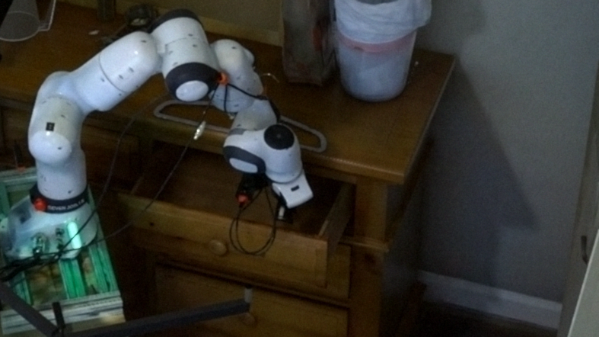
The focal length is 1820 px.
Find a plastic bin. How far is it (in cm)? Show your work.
Location: (377, 60)
Endpoints: (337, 28), (429, 18)
Size in the image = √((429 − 337)² + (28 − 18)²) = 93 px
Physical size ≈ 23.0 cm
Depth = focal length × physical size ÷ size in the image = 1820 × 23.0 ÷ 93 = 450.1 cm
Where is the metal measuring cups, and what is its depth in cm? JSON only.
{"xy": [148, 14], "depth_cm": 476.8}
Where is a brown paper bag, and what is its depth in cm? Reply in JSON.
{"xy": [314, 3], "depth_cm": 441.9}
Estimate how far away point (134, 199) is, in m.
4.391
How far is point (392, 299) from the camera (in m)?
4.794
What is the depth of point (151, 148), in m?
4.579
